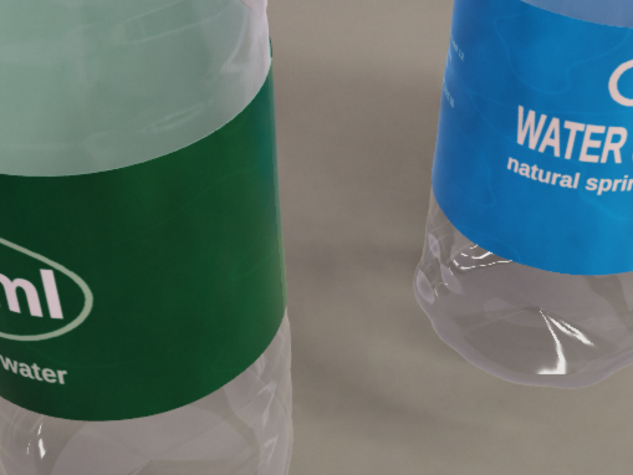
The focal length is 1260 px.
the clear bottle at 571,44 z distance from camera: 247mm
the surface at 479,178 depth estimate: 280mm
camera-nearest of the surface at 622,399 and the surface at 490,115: the surface at 490,115
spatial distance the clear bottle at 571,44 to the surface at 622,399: 108mm
